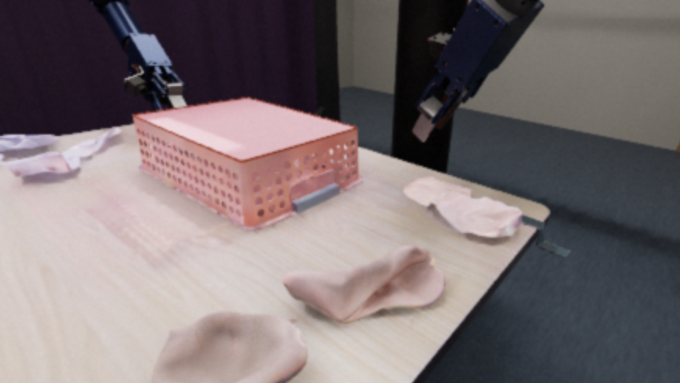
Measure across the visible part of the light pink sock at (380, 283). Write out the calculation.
Physical size: about 13.2 cm
Edge pixels: (302, 301), (439, 270)
Size in the image = sqrt((439 - 302)^2 + (301 - 270)^2) = 140 px
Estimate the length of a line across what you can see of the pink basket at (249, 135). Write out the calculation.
Physical size: about 30.0 cm
Edge pixels: (153, 177), (357, 148)
Size in the image = sqrt((357 - 153)^2 + (177 - 148)^2) = 206 px
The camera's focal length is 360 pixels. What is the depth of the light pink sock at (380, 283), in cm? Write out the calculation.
Depth = focal length * physical size / size in the image = 360 * 13.2 / 140 = 33.9 cm
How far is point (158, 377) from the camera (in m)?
0.22
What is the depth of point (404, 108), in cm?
88.4
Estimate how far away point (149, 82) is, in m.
0.64
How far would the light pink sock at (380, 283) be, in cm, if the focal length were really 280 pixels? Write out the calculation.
Depth = focal length * physical size / size in the image = 280 * 13.2 / 140 = 26.4 cm
